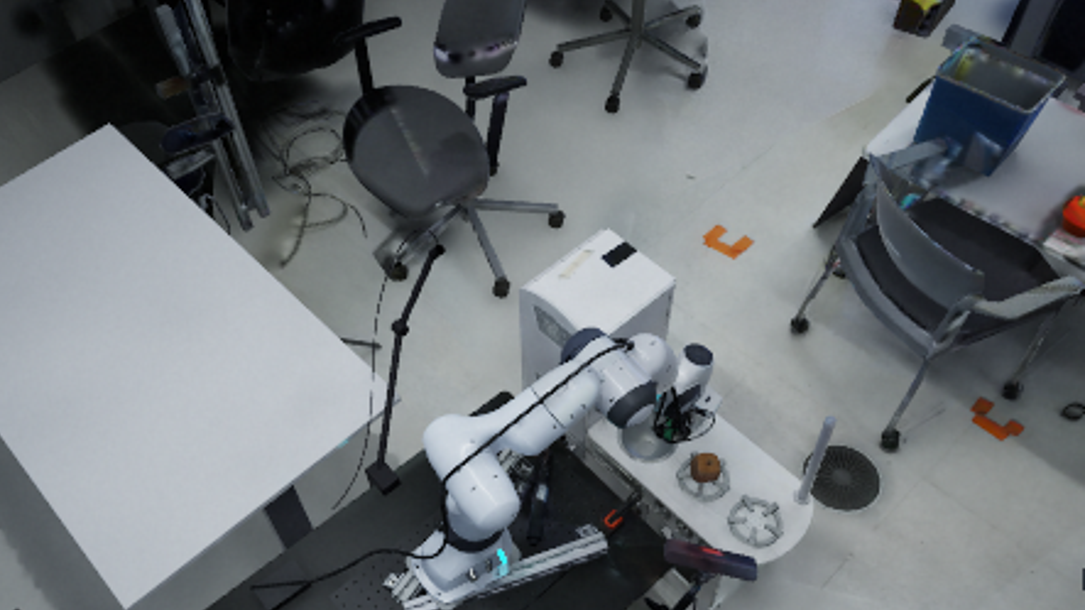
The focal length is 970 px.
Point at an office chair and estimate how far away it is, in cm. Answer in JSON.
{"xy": [611, 101], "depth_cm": 401.3}
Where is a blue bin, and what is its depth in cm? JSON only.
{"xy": [995, 79], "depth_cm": 289.1}
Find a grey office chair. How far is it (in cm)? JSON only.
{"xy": [449, 153], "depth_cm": 323.3}
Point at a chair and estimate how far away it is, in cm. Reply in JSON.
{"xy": [944, 302], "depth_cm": 267.0}
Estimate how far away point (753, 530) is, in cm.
241.5
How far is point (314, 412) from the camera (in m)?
2.407
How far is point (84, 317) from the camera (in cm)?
264.9
